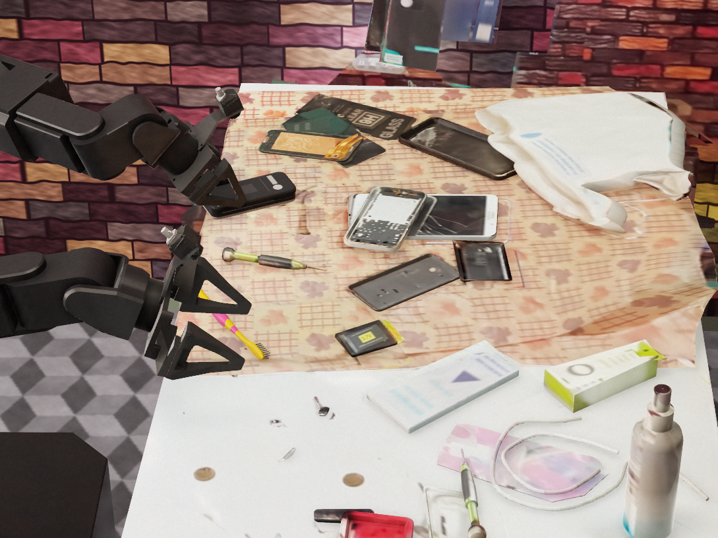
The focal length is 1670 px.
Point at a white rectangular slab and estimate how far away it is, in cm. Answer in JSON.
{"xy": [408, 392], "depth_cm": 184.0}
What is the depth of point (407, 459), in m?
1.759
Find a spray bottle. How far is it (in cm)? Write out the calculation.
Pixel: (654, 481)
Opposite edges: (627, 475), (678, 481)
Size in the image = √((678 - 627)² + (481 - 475)²) = 51 px
Actual size ≈ 4.9 cm
Depth = focal length · actual size / size in the image = 1670 · 4.9 / 51 = 160.5 cm
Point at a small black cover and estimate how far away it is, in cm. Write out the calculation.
Pixel: (478, 261)
Opposite edges: (456, 261), (507, 260)
Size in the image = √((507 - 456)² + (261 - 260)²) = 51 px
Actual size ≈ 6.4 cm
Depth = focal length · actual size / size in the image = 1670 · 6.4 / 51 = 209.6 cm
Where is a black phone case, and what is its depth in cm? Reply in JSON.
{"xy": [462, 149], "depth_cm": 231.4}
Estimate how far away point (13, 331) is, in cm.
179.0
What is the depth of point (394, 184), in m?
2.243
